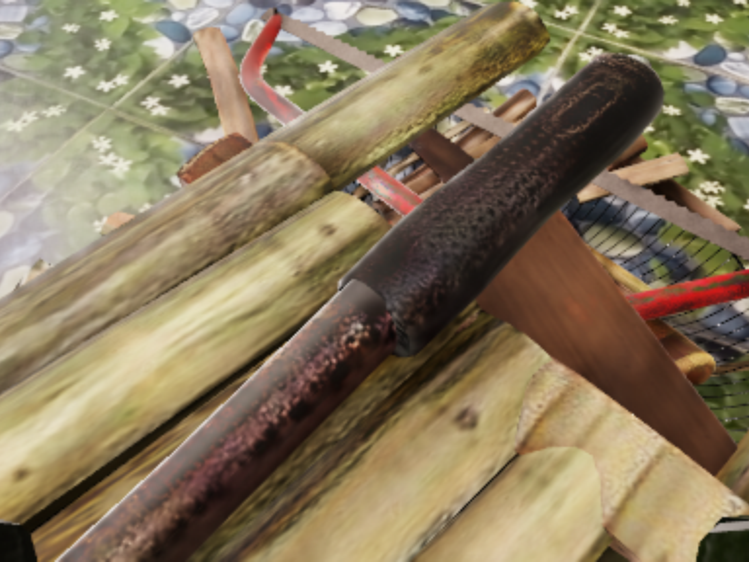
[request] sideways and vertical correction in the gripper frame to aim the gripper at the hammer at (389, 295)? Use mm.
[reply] 4 mm to the right; 19 mm down.
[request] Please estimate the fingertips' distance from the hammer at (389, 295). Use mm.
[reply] 85 mm.
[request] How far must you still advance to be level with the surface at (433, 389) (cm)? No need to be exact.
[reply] 8 cm.
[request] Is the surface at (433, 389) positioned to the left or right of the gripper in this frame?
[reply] Right.
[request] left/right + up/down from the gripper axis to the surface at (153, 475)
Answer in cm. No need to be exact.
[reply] 4 cm to the left; 3 cm down.
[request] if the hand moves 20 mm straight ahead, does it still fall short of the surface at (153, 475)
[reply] Yep.
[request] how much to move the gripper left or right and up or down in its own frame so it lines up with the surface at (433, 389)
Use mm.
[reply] 14 mm to the right; 41 mm down.
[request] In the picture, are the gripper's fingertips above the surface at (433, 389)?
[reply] Nope.
